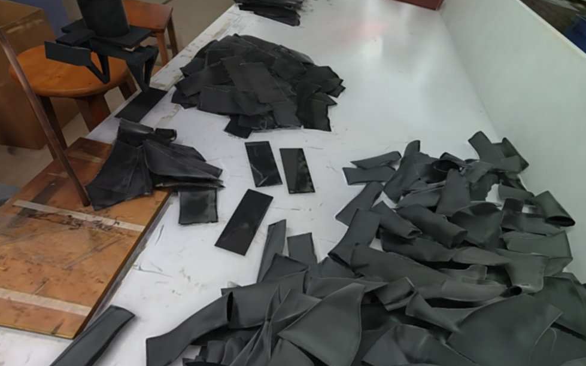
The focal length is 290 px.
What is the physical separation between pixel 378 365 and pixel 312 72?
68.6 cm

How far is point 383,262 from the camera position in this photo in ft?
1.19

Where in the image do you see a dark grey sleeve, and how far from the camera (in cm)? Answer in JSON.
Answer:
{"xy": [181, 337], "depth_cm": 32.5}

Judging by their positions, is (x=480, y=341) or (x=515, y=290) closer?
(x=480, y=341)

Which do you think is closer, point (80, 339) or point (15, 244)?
point (80, 339)

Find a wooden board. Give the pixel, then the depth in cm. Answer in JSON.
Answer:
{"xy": [45, 228], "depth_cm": 40.7}

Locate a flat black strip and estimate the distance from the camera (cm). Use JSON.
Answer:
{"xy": [140, 105], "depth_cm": 60.7}

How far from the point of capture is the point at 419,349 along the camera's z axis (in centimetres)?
25.3

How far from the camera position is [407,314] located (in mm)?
290

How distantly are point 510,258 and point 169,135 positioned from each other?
56.9 centimetres

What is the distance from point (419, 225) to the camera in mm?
441

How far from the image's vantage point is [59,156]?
36.8 centimetres

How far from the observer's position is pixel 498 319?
10.99 inches

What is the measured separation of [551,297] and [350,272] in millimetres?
259

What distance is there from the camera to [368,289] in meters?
0.30

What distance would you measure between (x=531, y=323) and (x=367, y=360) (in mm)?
188

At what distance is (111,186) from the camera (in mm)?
454

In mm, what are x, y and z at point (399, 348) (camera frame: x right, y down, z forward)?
(94, 144, 248)

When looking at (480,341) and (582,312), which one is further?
(582,312)

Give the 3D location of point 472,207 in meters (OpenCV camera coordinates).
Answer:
(0.283, 0.038, 0.430)
